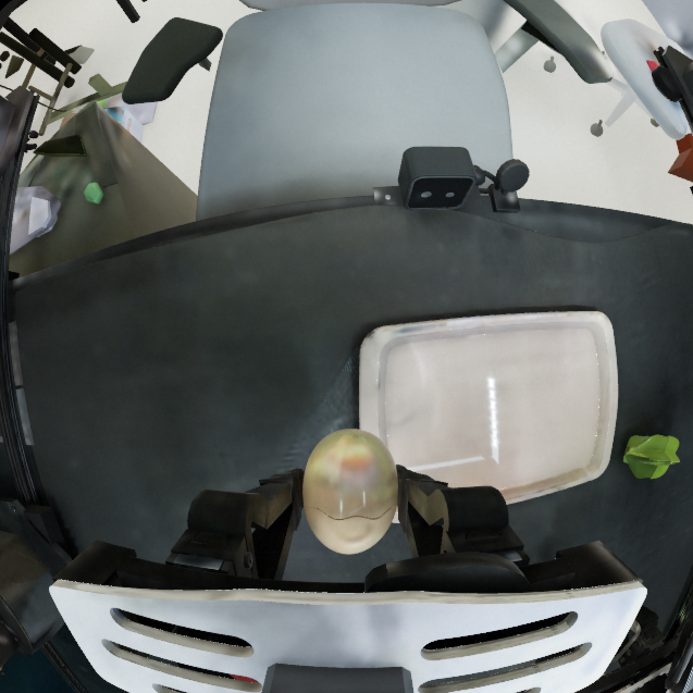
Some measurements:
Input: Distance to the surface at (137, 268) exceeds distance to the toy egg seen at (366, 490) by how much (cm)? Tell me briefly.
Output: It's 11.6 cm farther away.
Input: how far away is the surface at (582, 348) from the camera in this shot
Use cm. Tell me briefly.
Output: That's 24.4 cm.
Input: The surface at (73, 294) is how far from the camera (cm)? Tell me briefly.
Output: 24.5 cm.
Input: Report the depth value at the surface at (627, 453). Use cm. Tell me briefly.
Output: Estimated at 22.8 cm.
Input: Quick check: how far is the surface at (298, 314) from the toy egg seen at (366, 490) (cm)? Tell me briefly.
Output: Best guess: 14.7 cm.
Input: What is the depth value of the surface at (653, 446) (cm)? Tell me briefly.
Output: Looks like 21.9 cm.
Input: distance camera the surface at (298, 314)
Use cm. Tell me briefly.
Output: Roughly 24.6 cm.
